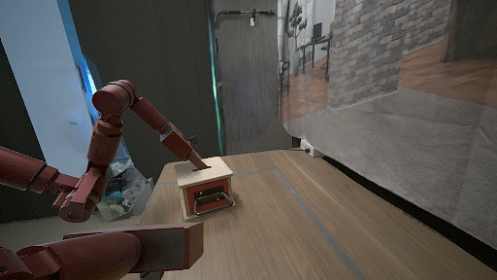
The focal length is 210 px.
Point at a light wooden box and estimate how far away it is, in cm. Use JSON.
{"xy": [214, 170], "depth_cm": 60.2}
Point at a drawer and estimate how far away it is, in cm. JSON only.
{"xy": [199, 199], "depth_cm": 55.7}
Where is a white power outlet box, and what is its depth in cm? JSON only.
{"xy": [314, 153], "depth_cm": 92.4}
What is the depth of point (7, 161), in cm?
45.5
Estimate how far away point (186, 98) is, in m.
1.95
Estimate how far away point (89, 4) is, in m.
1.63
